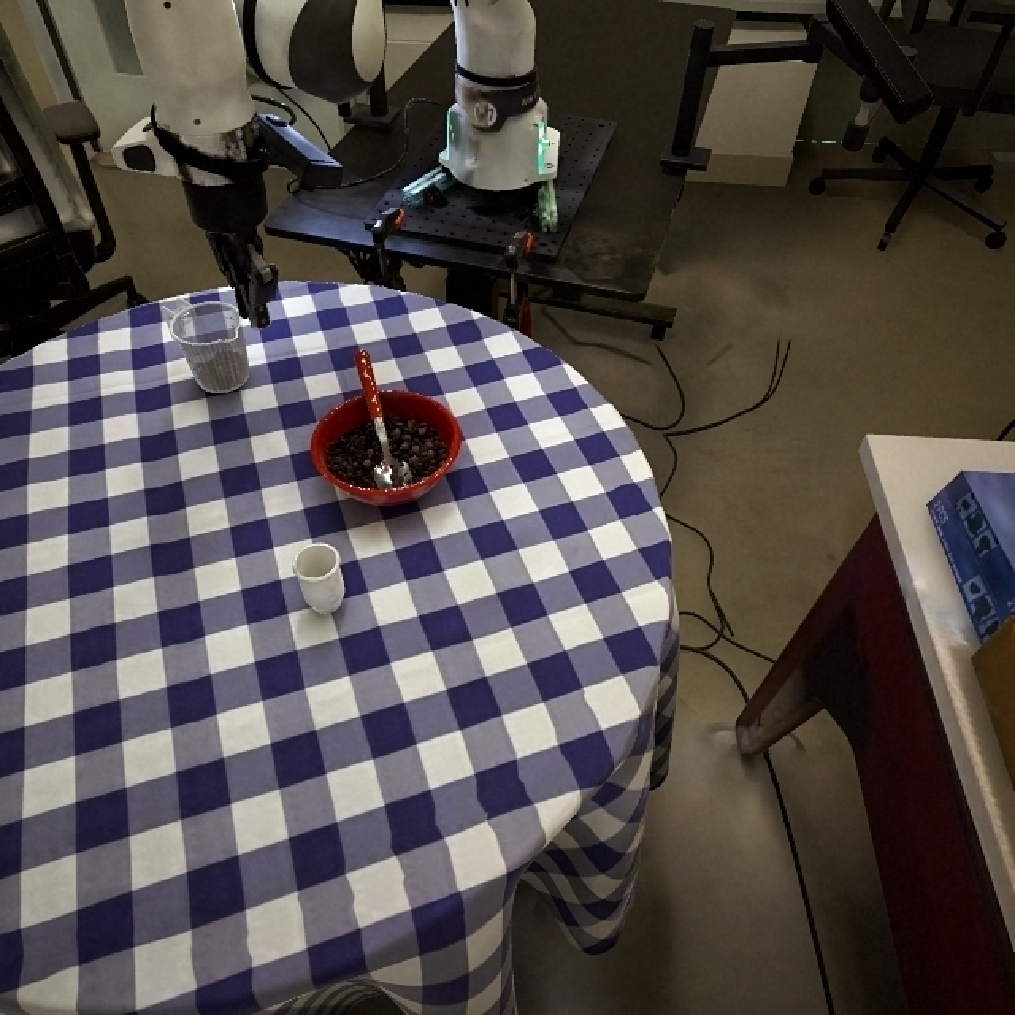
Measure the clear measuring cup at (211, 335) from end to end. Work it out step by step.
True span ≈ 11.1 cm
Edge pixels: (194, 304), (240, 386)
Apparent span = √((240 − 194)² + (386 − 304)²) = 94 px
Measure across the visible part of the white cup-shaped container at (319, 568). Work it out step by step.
True span ≈ 4.0 cm
Edge pixels: (299, 581), (342, 575)
Apparent span = √((342 − 299)² + (581 − 575)²) = 43 px
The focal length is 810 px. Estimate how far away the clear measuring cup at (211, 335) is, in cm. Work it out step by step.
Depth = focal length × true span ÷ apparent span = 810 × 11.1 ÷ 94 = 95.6 cm
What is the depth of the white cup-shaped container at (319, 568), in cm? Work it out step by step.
Depth = focal length × true span ÷ apparent span = 810 × 4.0 ÷ 43 = 75.3 cm
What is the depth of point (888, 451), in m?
0.965
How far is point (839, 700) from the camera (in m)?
1.018
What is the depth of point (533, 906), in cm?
132.6
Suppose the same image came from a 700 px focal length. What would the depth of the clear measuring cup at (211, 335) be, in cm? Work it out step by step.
Depth = focal length × true span ÷ apparent span = 700 × 11.1 ÷ 94 = 82.7 cm
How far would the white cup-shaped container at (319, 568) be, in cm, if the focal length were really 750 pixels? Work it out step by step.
Depth = focal length × true span ÷ apparent span = 750 × 4.0 ÷ 43 = 69.8 cm
